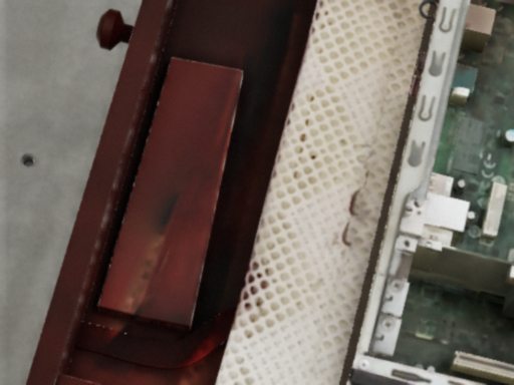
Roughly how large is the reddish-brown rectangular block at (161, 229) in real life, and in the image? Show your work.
True size ≈ 17.1 cm
Edge pixels: (143, 321), (197, 62)
Size in pixels = √((197 − 143)² + (321 − 62)²) = 265 px
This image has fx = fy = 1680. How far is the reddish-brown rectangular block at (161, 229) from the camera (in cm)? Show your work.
Distance = focal length × true size / size in pixels = 1680 × 17.1 / 265 = 108.4 cm
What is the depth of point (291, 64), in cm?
108.2
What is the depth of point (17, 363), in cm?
134.8
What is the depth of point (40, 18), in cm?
143.9
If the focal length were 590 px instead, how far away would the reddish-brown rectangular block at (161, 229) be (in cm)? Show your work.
Distance = focal length × true size / size in pixels = 590 × 17.1 / 265 = 38.1 cm
